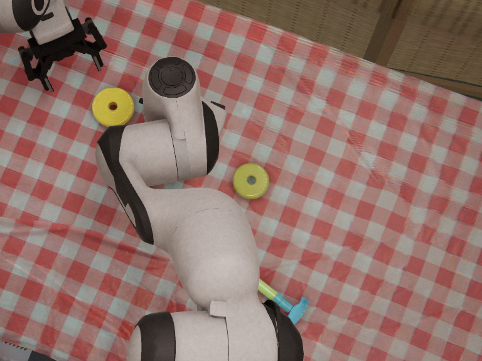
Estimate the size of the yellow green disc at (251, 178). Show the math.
Physical size ≈ 6.7 cm
Edge pixels: (251, 162), (251, 199)
Size in pixels = 199 − 162 = 37 px
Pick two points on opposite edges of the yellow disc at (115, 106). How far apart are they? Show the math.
Physical size ≈ 7.6 cm
Edge pixels: (92, 106), (134, 106)
Size in pixels = 134 − 92 = 42 px
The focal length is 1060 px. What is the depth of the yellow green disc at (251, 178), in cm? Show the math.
Distance from the camera = focal length × physical size ÷ size in pixels = 1060 × 6.7 ÷ 37 = 191.9 cm
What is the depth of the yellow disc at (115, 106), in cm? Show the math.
Distance from the camera = focal length × physical size ÷ size in pixels = 1060 × 7.6 ÷ 42 = 191.8 cm
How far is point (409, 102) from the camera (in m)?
1.991
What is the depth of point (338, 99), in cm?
198.6
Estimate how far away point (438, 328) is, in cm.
189.1
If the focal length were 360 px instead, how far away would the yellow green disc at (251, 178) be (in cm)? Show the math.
Distance from the camera = focal length × physical size ÷ size in pixels = 360 × 6.7 ÷ 37 = 65.2 cm
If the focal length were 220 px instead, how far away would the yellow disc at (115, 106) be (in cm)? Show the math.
Distance from the camera = focal length × physical size ÷ size in pixels = 220 × 7.6 ÷ 42 = 39.8 cm
